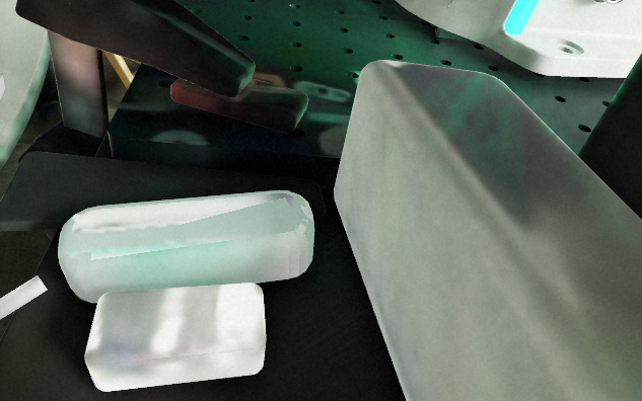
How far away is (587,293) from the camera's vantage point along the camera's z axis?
0.08 meters

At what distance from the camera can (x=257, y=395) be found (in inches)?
4.32

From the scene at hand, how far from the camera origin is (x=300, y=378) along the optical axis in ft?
0.38

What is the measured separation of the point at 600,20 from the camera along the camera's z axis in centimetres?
24.3

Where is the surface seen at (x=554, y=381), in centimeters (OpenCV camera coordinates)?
(3.3, 2.6, 6.7)

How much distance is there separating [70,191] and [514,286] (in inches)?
5.03

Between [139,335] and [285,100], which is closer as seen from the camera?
[139,335]

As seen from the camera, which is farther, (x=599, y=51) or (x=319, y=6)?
(x=319, y=6)

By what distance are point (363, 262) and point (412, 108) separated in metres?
0.05

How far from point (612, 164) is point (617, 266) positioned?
0.182 feet

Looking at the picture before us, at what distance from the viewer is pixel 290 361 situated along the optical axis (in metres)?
0.12

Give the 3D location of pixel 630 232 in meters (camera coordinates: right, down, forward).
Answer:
(0.062, 0.006, 0.093)

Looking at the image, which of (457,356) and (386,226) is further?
(386,226)

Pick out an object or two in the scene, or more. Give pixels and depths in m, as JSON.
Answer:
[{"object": "small white block", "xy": [140, 337], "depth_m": 0.101}]

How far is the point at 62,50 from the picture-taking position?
18.4cm

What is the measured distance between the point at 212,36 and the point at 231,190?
0.06 m

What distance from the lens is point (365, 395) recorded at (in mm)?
114

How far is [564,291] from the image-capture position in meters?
0.08
